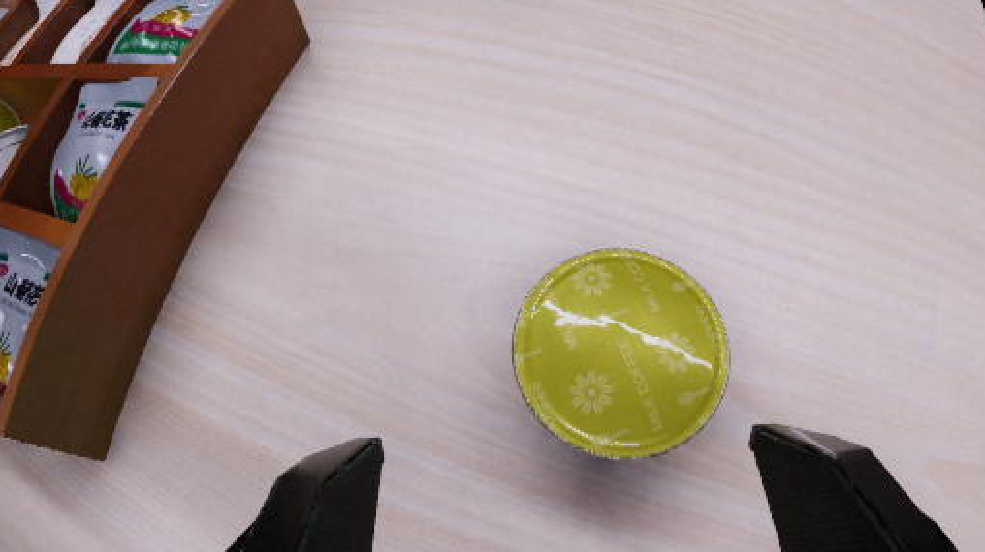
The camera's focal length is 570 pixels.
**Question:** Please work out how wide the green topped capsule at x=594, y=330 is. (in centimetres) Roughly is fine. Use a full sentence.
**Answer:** In reality, the green topped capsule at x=594, y=330 is 5 cm wide.

